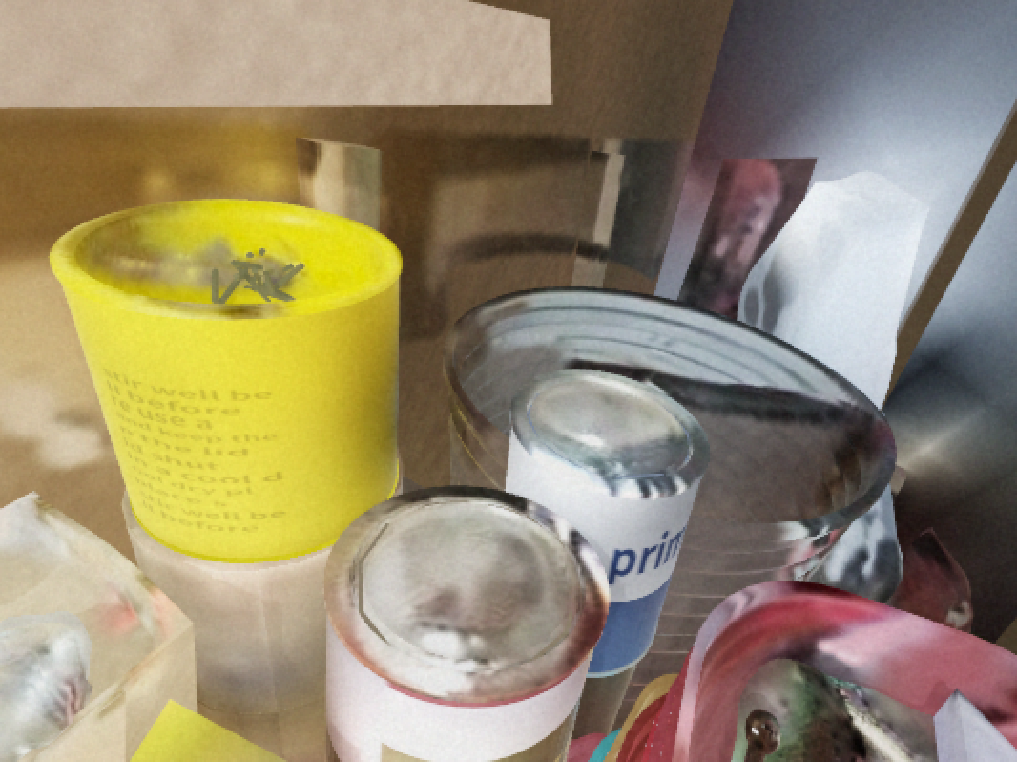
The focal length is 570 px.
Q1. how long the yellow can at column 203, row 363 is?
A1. about 20.5 centimetres

